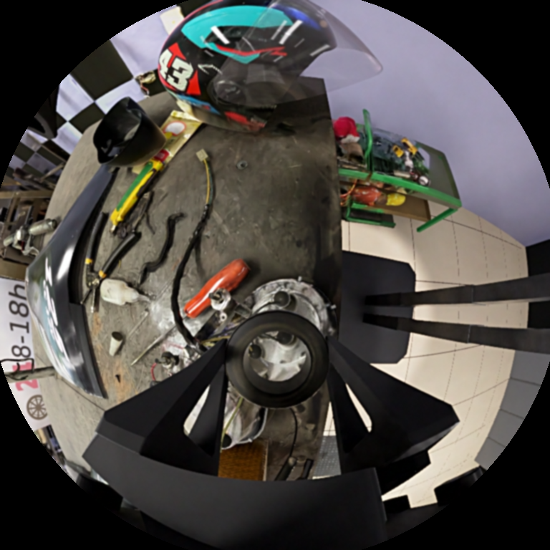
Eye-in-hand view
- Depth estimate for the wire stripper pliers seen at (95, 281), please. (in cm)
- It's roughly 23.5 centimeters from the lens.
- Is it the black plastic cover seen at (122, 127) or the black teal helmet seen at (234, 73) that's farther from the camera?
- I'd go with the black plastic cover.
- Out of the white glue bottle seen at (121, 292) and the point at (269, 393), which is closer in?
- The point at (269, 393) is nearer.
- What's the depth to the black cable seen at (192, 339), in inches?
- It's 5.9 inches away.
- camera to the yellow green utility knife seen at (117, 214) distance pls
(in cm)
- It's 24.3 centimeters away.
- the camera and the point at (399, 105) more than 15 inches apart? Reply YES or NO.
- YES
